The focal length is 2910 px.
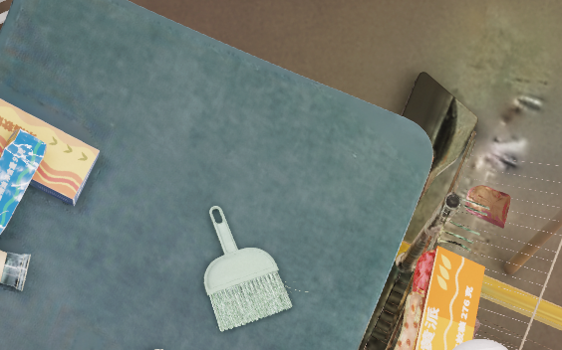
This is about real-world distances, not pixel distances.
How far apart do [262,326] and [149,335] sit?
0.576 ft

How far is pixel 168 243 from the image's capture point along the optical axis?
4507 millimetres

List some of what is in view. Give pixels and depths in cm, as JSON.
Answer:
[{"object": "green brush", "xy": [232, 269], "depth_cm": 450.3}, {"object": "blue cookie box", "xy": [3, 186], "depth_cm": 439.7}]

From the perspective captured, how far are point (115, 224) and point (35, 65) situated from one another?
11.15 inches

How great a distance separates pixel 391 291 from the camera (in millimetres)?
5156

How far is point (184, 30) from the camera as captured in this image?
4.593 m

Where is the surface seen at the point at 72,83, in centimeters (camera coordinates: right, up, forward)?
(-32.7, 14.5, 454.7)

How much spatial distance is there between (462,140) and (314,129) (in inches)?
31.63

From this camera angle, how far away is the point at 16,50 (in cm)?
454.8

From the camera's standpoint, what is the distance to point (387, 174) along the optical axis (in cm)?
458.1

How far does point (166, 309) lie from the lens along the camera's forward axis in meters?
4.482

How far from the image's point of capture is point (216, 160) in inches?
179.10

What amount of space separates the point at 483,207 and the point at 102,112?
65.5 cm

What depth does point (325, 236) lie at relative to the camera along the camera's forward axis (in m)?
4.544

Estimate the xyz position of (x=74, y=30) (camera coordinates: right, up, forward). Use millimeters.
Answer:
(-325, 228, 4568)
